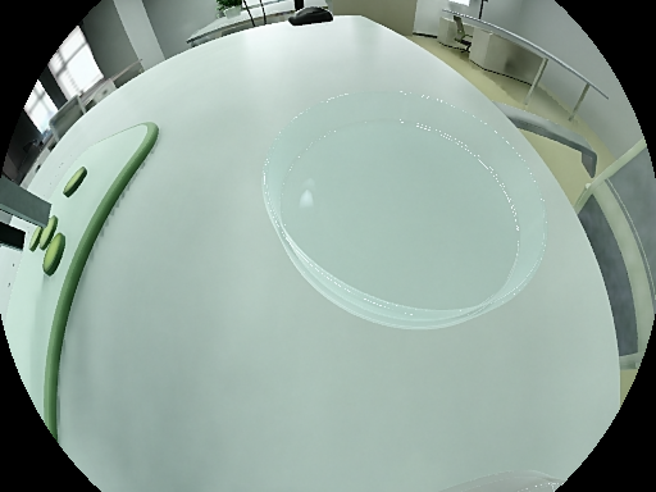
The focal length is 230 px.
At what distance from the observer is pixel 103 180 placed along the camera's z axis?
4.00 inches

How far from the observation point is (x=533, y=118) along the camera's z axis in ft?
0.782

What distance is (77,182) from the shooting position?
106mm

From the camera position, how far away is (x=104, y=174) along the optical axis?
10.5cm

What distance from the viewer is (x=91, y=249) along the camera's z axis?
0.083 meters

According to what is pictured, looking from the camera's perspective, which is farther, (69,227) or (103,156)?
(103,156)

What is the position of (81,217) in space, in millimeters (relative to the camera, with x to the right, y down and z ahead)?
(-162, -19, 88)

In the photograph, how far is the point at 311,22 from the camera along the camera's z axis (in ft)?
1.022

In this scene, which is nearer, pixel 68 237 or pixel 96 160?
pixel 68 237

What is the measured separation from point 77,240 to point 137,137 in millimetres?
90

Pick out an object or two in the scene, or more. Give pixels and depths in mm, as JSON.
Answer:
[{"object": "black computer mouse", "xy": [315, 14], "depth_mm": 298}, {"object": "green cucumber slice", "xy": [81, 173], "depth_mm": 109}, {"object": "clear petri dish", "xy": [399, 236], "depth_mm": 70}]

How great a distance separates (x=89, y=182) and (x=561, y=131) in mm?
649

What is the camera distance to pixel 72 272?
2.74 inches

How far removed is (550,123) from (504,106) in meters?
0.117

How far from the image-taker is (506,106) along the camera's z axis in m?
0.251

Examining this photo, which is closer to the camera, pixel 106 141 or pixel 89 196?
pixel 89 196

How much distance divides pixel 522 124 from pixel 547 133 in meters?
0.064

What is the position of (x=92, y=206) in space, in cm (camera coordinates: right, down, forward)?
(-14.8, -2.5, 9.0)
